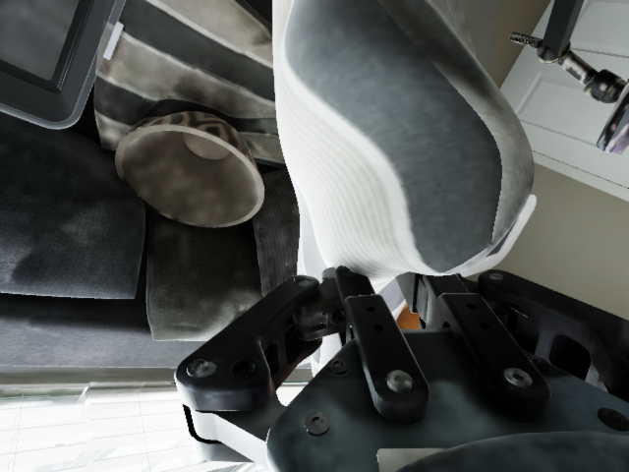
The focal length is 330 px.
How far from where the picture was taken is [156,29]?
608 mm

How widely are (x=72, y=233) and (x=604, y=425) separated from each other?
0.689 m

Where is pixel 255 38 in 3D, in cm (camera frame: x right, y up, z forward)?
(-12.5, 41.6, 69.8)

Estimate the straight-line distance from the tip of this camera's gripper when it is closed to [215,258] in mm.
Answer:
706

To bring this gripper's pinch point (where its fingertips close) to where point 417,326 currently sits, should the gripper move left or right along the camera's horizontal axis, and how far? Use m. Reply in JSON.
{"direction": "right", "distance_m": 0.437}

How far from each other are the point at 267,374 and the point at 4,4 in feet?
2.856

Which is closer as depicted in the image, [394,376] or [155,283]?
[394,376]

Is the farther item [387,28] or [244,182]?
[244,182]

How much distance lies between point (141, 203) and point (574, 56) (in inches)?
32.58

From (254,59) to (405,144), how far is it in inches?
28.35

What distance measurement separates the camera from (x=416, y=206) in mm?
75

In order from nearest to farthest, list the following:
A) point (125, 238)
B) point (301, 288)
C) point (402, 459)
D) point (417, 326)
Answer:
point (402, 459)
point (301, 288)
point (125, 238)
point (417, 326)

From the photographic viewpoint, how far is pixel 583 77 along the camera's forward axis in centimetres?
45.2

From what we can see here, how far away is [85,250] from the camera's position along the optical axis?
22.72 inches

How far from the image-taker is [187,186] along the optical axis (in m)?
0.845

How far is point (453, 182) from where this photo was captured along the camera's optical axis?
0.071m

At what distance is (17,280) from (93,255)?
0.354 ft

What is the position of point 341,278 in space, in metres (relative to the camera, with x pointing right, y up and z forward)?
(0.010, -0.016, 0.120)

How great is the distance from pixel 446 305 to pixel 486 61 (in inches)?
61.94

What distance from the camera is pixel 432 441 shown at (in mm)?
65

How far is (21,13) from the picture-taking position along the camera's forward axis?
0.607 meters

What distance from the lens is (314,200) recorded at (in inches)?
5.53

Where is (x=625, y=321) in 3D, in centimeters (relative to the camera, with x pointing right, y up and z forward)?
(8.8, -2.4, 9.4)

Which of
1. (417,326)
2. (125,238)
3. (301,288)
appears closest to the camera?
(301,288)

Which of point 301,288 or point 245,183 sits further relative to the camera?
point 245,183

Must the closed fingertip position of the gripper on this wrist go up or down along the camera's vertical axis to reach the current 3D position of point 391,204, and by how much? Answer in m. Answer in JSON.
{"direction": "up", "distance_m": 0.018}

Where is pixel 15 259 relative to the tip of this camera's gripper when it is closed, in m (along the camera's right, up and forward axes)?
(-0.496, -0.026, 0.342)
